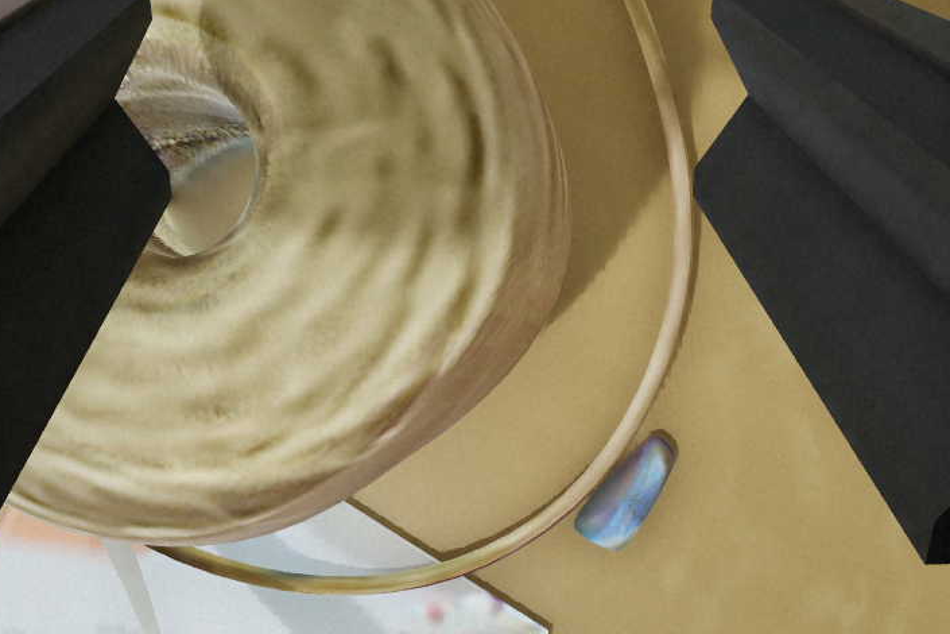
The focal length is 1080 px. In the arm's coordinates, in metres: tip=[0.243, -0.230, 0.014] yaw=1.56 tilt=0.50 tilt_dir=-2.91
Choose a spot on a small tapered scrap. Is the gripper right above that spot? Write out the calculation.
Small tapered scrap: at (616, 514)
Going straight down, the gripper lands at: (447, 112)
Error right in the picture ≈ 0.022 m
Error up in the picture ≈ -0.060 m
Picture right, in the arm's axes = (cos(yaw), sin(yaw)) = (cos(1.56), sin(1.56)) = (0.011, 1.000)
Picture up, in the arm's axes = (-sin(yaw), cos(yaw)) = (-1.000, 0.011)
Move = error right * picture right + error up * picture up = 0.022 * (0.011, 1.000) + (-0.060) * (-1.000, 0.011) = (0.060, 0.021) m
Goal = tip + move = (0.243, -0.230) + (0.060, 0.021) = (0.303, -0.209) m
Distance to move = sqrt(0.060^2 + 0.021^2) = 0.064 m
Lined up (within 0.02 m)? 0.064 >= 0.02, so no
